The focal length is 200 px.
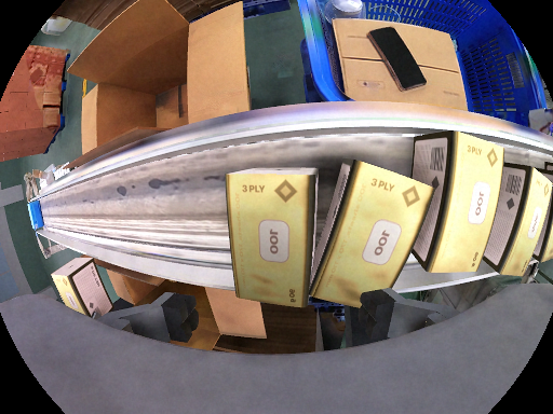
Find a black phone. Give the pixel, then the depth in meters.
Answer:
(409,73), 0.314 meters

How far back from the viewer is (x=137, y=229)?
0.992 feet

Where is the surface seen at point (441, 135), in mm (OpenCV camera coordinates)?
(134, -59, 121)

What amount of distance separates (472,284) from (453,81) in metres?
0.90

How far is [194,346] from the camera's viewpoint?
1.273 ft

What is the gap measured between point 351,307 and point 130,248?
0.67 metres

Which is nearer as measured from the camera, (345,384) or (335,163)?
(345,384)

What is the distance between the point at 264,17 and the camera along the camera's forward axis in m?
0.86

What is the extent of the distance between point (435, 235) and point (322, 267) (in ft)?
0.32

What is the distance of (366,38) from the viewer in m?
0.32

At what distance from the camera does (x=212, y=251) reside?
0.908 feet

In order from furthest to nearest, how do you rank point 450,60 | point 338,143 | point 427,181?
point 450,60
point 338,143
point 427,181

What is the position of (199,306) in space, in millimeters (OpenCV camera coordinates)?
(-236, 305, 541)

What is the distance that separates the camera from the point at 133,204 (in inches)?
11.45

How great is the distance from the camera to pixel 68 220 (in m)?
0.40

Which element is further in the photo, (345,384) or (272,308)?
(272,308)

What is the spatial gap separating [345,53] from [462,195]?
0.41m

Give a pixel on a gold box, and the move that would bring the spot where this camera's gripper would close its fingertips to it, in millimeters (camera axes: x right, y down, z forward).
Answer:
(255,195), offset (-16, -57, 64)

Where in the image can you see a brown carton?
(364, 61)

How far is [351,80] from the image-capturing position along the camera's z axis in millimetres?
359
